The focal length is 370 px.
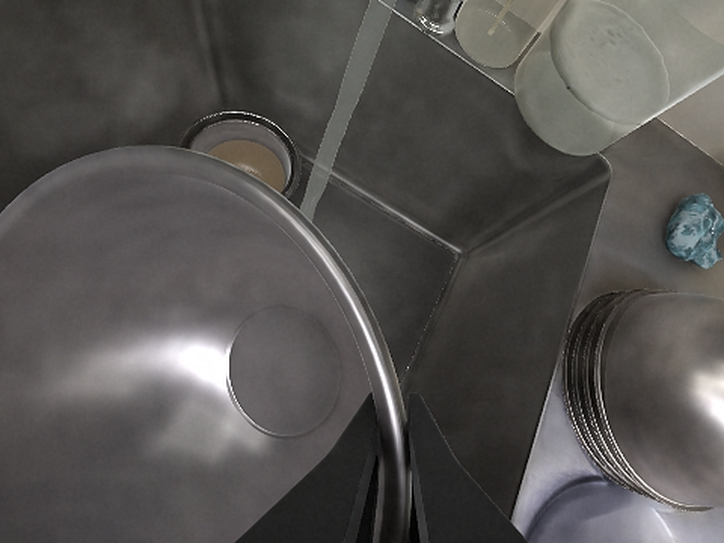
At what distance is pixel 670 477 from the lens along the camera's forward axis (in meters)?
0.236

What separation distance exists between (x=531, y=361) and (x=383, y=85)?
1.165ft

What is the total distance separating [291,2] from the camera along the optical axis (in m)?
0.410

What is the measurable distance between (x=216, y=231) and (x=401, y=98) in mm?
368

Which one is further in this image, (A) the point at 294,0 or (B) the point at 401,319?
(B) the point at 401,319

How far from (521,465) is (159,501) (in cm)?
24.8

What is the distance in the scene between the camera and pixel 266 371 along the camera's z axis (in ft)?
0.617

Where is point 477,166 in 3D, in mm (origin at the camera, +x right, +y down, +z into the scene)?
(158, -141, 479)

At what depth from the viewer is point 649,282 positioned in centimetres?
34.5

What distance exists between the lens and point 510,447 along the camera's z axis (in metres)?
0.302

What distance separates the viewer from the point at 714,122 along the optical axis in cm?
38.3

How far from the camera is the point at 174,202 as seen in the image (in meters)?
0.136

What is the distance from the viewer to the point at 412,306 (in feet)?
2.086

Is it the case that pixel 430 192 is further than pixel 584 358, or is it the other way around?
pixel 430 192

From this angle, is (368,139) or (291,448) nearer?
(291,448)

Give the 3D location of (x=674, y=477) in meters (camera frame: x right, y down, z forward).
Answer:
(0.217, 0.142, 0.234)

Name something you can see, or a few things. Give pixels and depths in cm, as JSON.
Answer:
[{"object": "running faucet", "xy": [320, 171], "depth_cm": 30.5}]

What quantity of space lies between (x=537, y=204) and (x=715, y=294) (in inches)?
8.57
